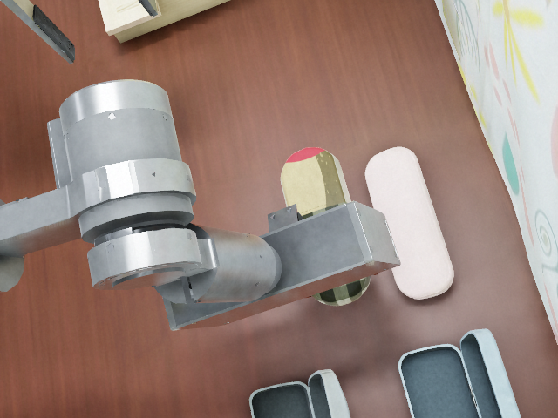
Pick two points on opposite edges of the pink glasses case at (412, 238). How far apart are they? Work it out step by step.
True size ≈ 16.0 cm
Endpoints: (384, 150), (431, 296)
Size in the image = √((431 - 384)² + (296 - 150)²) = 153 px
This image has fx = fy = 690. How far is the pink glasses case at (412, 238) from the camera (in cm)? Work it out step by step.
Distance from the camera = focal length · true size / size in the image = 690 · 16.0 / 153 = 72.2 cm
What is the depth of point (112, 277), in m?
0.339
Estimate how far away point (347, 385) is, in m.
0.682
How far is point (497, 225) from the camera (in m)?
0.704
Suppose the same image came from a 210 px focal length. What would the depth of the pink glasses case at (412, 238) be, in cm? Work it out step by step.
Distance from the camera = focal length · true size / size in the image = 210 · 16.0 / 153 = 22.0 cm
